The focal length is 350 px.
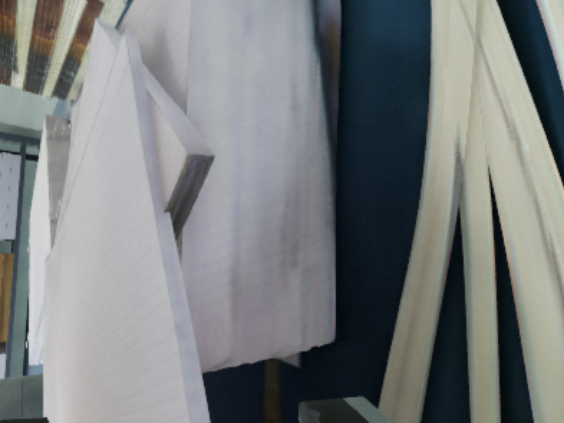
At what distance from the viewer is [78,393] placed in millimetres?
229

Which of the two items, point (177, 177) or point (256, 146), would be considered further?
point (256, 146)

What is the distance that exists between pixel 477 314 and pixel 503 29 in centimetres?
13.3

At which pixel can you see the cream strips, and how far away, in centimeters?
(467, 29), 20.7 centimeters

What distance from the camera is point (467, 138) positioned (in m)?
0.21

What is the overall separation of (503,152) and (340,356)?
0.15m

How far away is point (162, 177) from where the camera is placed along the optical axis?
6.53 inches

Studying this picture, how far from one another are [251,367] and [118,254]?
184 millimetres

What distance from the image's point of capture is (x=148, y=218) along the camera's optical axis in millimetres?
160

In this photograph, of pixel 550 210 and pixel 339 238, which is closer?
pixel 550 210

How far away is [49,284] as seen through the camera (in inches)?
16.06

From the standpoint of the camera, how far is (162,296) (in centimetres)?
14.3

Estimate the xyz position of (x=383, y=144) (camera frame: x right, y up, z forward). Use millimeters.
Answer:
(56, 42, 252)

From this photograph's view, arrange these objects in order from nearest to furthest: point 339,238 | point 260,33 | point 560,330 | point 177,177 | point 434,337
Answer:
1. point 177,177
2. point 560,330
3. point 434,337
4. point 260,33
5. point 339,238

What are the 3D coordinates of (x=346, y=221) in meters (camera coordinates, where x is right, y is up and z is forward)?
(0.036, -0.008, 0.264)

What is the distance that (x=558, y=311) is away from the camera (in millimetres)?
184

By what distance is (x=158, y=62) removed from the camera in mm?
232

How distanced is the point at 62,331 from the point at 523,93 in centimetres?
39.6
